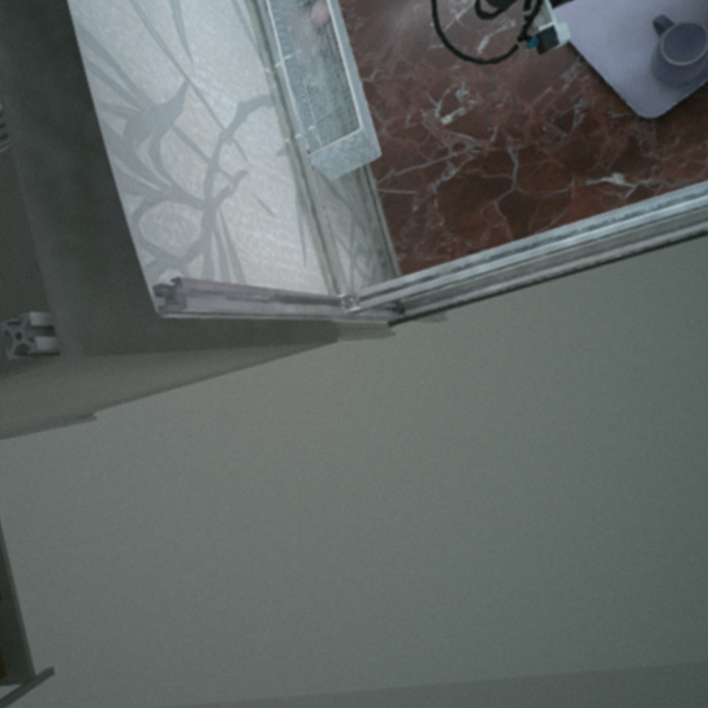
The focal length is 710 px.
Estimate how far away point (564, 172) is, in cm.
135.2
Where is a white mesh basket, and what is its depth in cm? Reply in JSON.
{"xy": [289, 67], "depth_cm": 122.7}
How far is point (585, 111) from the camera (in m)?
1.335
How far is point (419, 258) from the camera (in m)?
1.462
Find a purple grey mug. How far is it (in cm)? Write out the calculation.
Pixel: (669, 60)
Endpoints: (678, 84), (682, 21)
Apparent size = sqrt((682 - 678)**2 + (84 - 21)**2) = 63 px
Physical size ~ 10.7 cm
Distance from the camera = focal length * physical size / apparent size = 710 * 10.7 / 63 = 120.6 cm
